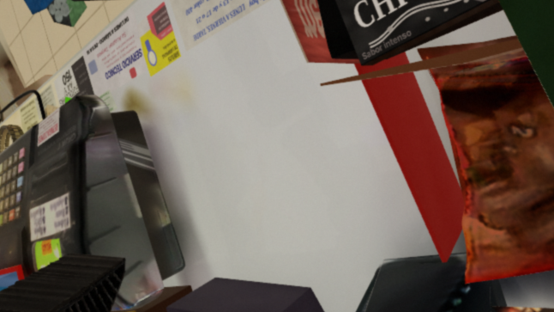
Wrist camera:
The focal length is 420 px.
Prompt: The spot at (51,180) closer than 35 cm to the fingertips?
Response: Yes.

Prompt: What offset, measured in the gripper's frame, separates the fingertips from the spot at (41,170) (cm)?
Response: Left 19.8 cm; down 4.1 cm; forward 20.7 cm.

